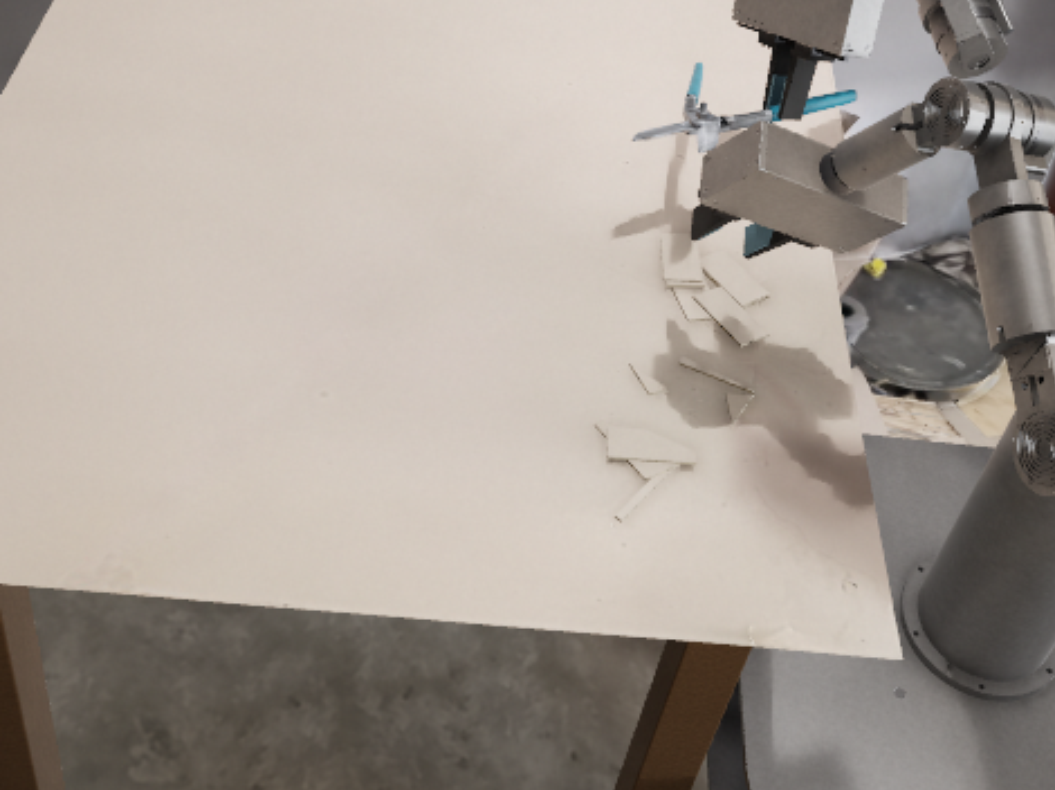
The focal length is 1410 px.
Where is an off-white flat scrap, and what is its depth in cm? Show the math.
Location: (645, 445)
Opposite edges: (606, 442), (686, 448)
Apparent size = √((686 − 606)² + (448 − 442)²) = 80 px
Actual size ≈ 6.7 cm
Depth = focal length × actual size / apparent size = 1410 × 6.7 / 80 = 118.1 cm
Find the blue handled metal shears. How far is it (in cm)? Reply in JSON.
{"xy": [705, 126], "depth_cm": 133.5}
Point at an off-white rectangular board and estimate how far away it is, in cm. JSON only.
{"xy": [728, 317], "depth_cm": 131.6}
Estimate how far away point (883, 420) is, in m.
2.338
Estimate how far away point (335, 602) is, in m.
0.991
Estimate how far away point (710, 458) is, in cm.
118.0
